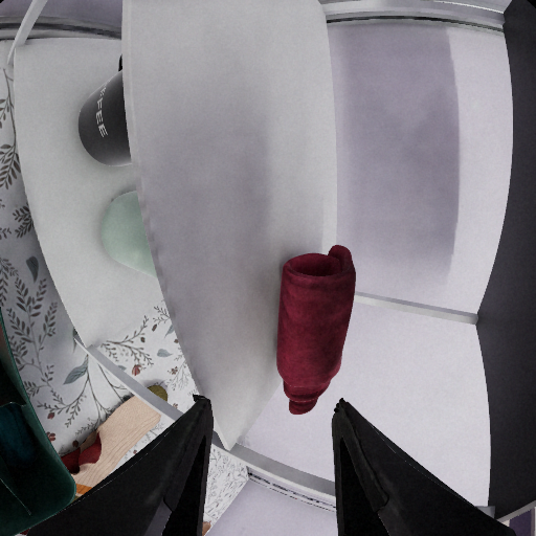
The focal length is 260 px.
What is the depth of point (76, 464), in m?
0.187
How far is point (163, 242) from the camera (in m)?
0.069
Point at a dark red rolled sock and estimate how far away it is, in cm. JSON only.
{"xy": [309, 327], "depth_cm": 12.2}
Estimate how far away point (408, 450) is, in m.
0.398
